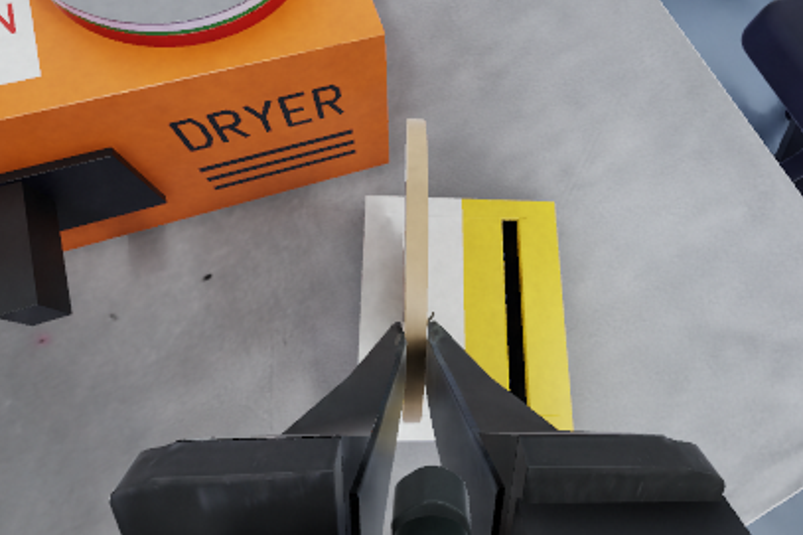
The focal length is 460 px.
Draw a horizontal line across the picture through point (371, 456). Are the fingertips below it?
No.
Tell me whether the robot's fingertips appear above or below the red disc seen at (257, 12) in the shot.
The robot's fingertips appear below the red disc seen at (257, 12) in the shot.
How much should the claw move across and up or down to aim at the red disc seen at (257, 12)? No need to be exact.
I'd say 6 cm left and 9 cm up.
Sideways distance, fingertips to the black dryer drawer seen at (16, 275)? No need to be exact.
Just about 15 cm left.
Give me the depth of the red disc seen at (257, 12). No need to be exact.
Depth: 18 cm.
